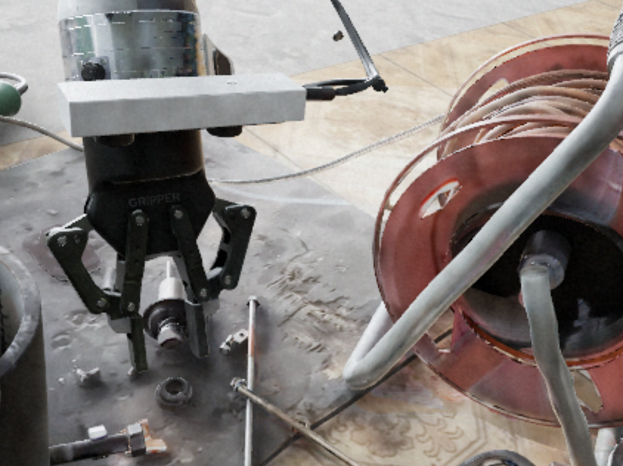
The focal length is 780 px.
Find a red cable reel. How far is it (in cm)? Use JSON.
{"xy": [610, 280], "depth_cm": 51.6}
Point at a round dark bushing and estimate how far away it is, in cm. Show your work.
Pixel: (166, 385)
Endpoints: (155, 394), (193, 394)
Span in the image = 193 - 155 = 38 px
Real span ≈ 2.5 cm
Distance = focal length * real span / span in the image = 780 * 2.5 / 38 = 51.3 cm
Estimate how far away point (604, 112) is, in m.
0.39
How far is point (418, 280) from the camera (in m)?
0.53
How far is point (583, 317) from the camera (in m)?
0.54
